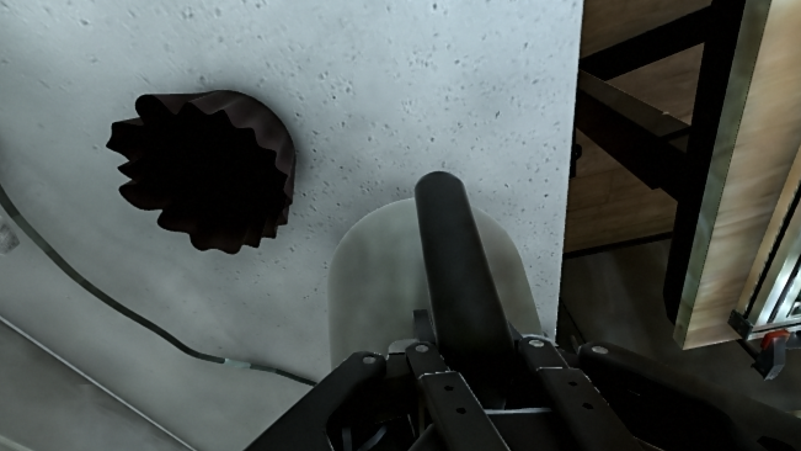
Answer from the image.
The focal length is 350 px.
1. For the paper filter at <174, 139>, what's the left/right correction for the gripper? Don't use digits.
Left one hundred ninety-four millimetres.
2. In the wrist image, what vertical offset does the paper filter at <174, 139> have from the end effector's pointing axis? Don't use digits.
Up ninety-six millimetres.
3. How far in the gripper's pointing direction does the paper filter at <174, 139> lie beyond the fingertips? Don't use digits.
One hundred thirty-two millimetres.
